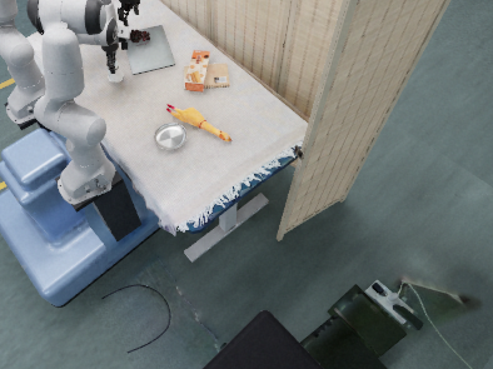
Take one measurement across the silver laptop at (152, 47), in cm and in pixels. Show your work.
True span ~ 20.3 cm
Edges: (127, 54), (168, 44)
Apparent span = sqrt((168 - 127)**2 + (54 - 44)**2) = 42 px
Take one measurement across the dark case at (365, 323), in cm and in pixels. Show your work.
True span ~ 17.8 cm
Edges: (355, 334), (380, 307)
Apparent span = sqrt((380 - 355)**2 + (334 - 307)**2) = 37 px
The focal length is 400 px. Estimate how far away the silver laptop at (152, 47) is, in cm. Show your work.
Distance = focal length * true span / apparent span = 400 * 20.3 / 42 = 193.3 cm
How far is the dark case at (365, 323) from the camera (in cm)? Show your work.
Distance = focal length * true span / apparent span = 400 * 17.8 / 37 = 192.4 cm
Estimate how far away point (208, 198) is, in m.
1.508
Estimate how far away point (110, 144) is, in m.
1.670
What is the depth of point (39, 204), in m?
1.659
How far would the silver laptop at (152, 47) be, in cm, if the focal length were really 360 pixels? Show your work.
Distance = focal length * true span / apparent span = 360 * 20.3 / 42 = 174.0 cm
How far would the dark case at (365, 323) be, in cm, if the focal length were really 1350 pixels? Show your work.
Distance = focal length * true span / apparent span = 1350 * 17.8 / 37 = 649.5 cm
